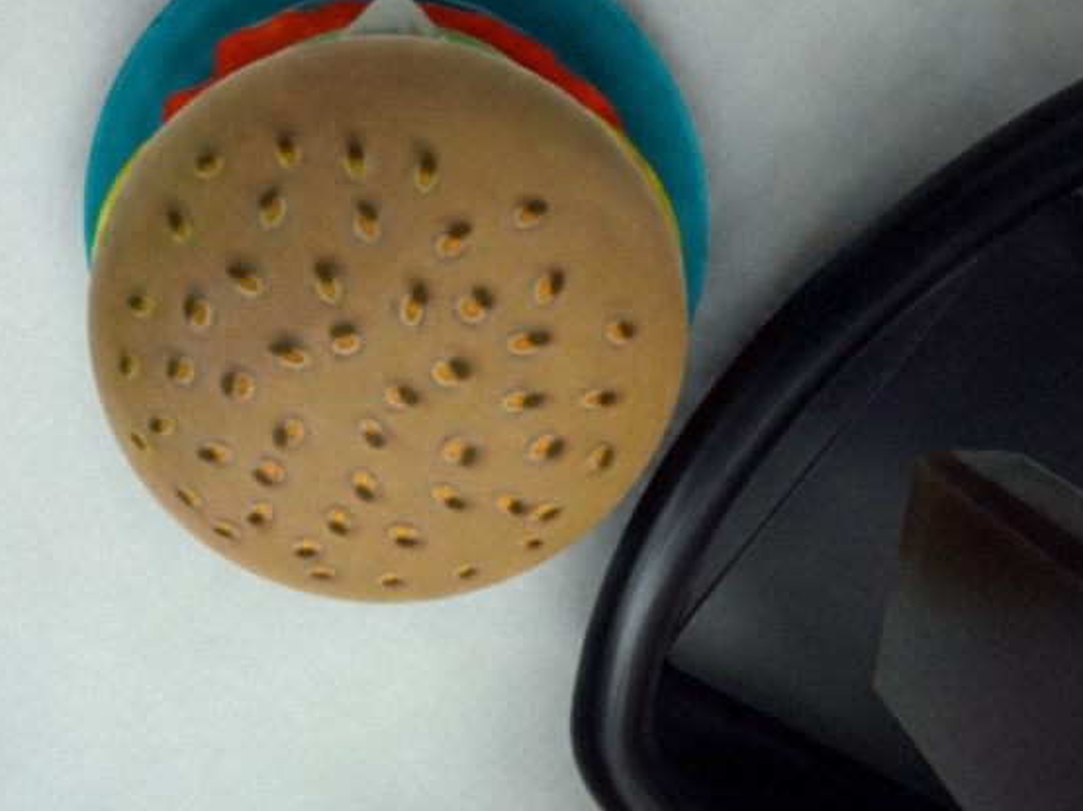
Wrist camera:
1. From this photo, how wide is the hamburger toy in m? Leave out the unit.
0.062
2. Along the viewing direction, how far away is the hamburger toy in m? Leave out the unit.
0.080
